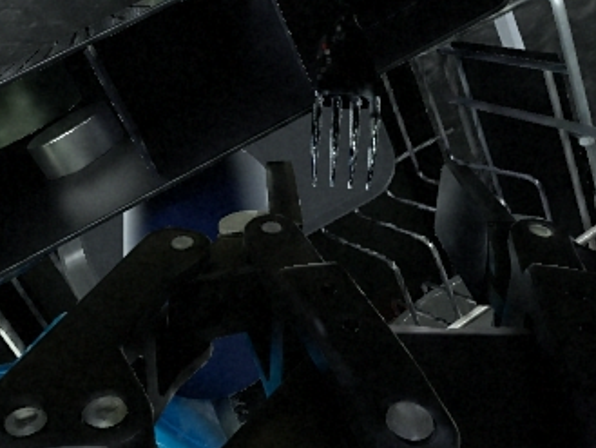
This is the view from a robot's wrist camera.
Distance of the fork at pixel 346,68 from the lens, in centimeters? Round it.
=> 22
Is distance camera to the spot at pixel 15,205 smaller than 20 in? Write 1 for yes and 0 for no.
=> 1
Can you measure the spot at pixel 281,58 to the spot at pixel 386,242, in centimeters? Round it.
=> 23
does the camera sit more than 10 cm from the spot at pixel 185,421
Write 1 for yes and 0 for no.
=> 1
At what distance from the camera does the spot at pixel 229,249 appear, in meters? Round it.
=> 0.13
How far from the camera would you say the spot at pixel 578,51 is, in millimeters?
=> 460
